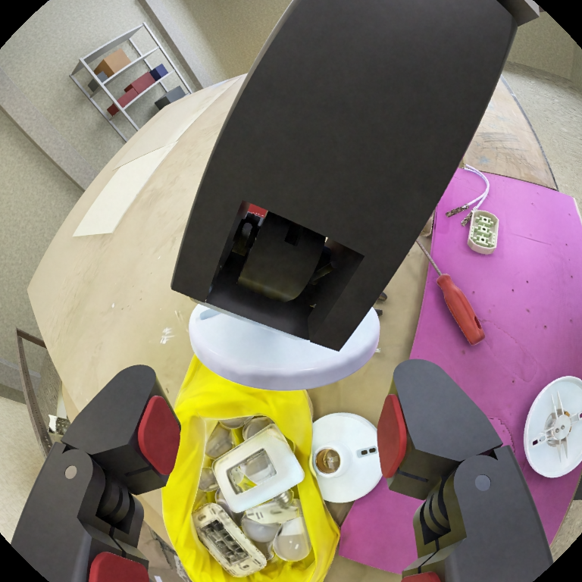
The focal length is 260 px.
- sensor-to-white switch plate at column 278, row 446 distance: 240mm
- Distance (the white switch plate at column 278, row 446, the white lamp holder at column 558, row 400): 325mm
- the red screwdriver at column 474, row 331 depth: 242mm
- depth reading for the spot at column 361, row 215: 42mm
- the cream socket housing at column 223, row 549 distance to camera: 198mm
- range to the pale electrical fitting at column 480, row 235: 307mm
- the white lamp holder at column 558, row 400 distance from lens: 162mm
